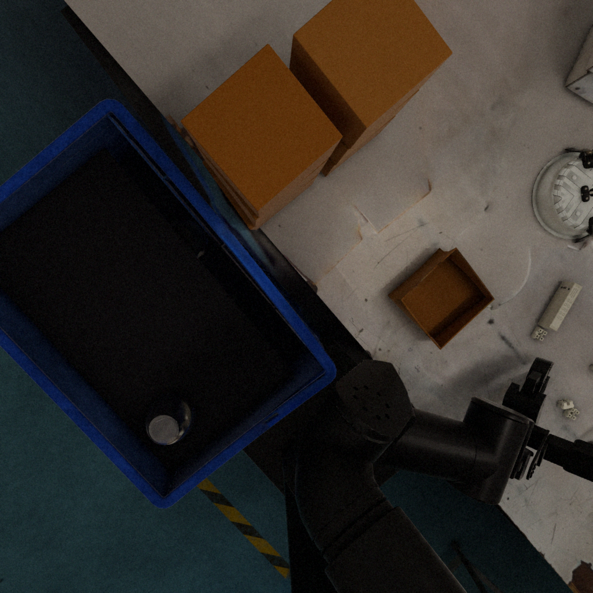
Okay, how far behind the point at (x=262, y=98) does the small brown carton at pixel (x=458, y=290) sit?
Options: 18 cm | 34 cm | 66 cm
34 cm
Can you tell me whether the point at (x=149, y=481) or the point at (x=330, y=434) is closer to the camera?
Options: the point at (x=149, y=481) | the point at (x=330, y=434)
the point at (x=330, y=434)
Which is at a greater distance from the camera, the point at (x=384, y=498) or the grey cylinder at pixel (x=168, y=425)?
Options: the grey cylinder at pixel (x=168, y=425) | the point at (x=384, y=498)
the grey cylinder at pixel (x=168, y=425)
